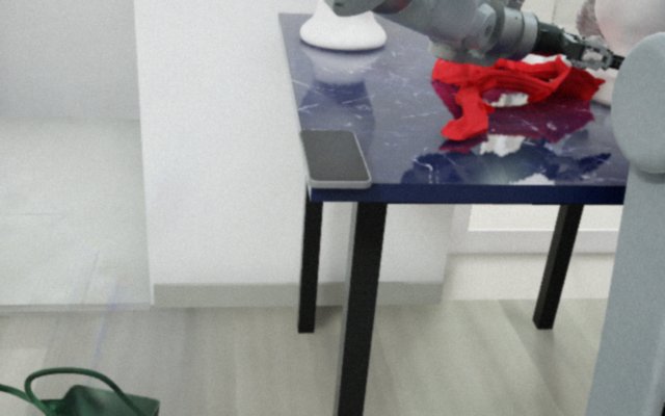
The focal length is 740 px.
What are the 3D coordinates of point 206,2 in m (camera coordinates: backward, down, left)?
(-1.571, -0.434, 0.267)

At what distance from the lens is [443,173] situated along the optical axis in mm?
922

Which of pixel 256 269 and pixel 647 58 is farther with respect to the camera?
pixel 256 269

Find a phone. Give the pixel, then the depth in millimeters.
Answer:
(336, 156), 922 millimeters

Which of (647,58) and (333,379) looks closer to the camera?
(647,58)

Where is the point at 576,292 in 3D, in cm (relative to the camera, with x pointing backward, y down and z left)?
(-209.9, 23.9, -68.9)

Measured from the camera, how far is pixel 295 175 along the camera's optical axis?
1.786 meters

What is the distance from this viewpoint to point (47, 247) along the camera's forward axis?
6.968 ft

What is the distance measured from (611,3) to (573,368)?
0.975 m

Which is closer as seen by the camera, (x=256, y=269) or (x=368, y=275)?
(x=368, y=275)

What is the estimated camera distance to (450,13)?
0.892 meters

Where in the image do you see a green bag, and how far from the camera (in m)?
[112, 401], 1.345 m

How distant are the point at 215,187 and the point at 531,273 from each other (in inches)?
38.61

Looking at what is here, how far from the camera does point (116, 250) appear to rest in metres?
2.134

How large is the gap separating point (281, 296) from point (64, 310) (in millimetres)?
542

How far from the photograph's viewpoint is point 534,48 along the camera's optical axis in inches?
42.93

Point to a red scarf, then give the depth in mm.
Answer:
(575, 84), 1194 mm

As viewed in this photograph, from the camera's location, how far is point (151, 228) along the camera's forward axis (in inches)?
71.16

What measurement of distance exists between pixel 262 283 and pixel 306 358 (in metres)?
0.250

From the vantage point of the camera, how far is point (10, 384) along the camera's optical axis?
1.622m
